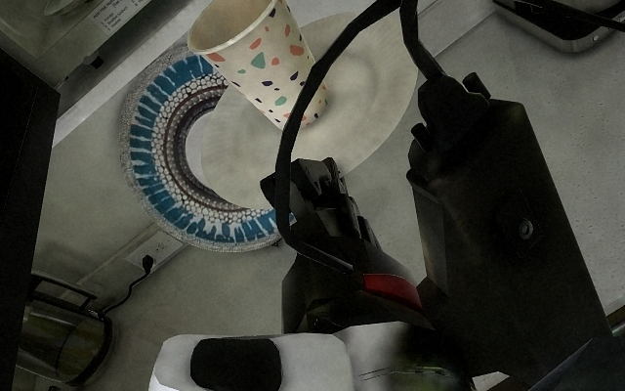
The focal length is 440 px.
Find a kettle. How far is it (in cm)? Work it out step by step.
Position in the image: (62, 330)
Endpoints: (46, 378), (77, 284)
Apparent span = sqrt((77 - 46)^2 + (378 - 284)^2) = 99 px
True span ≈ 21.0 cm
Distance from the camera = focal length * true span / apparent span = 440 * 21.0 / 99 = 93.3 cm
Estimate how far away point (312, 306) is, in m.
0.191
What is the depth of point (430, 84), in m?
0.124
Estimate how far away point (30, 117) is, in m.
0.397
